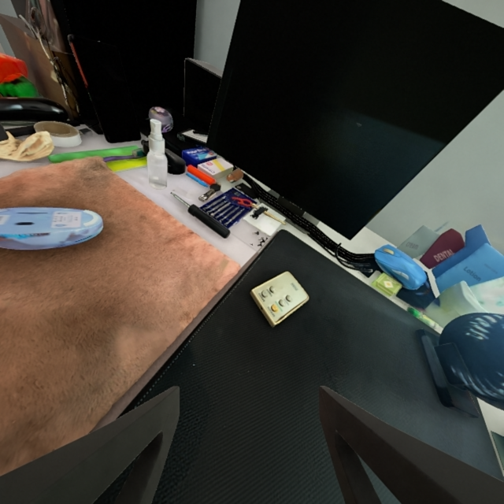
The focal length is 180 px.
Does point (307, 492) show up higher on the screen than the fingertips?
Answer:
No.
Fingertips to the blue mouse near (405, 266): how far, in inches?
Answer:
Roughly 16.5in.
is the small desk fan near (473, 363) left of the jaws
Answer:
No.
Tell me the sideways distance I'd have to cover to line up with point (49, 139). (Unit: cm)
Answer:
Left: 31.6cm.
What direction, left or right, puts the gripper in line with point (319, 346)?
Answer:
Right.
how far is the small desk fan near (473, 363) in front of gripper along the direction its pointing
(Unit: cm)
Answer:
Roughly 16.0cm.
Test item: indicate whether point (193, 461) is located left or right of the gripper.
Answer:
Left.
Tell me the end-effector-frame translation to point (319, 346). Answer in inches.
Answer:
Right: 3.6in, down: 2.3in, forward: 6.1in.
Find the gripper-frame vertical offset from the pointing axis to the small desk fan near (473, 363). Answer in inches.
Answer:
Down: 3.2in.
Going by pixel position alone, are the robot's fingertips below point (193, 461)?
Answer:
No.
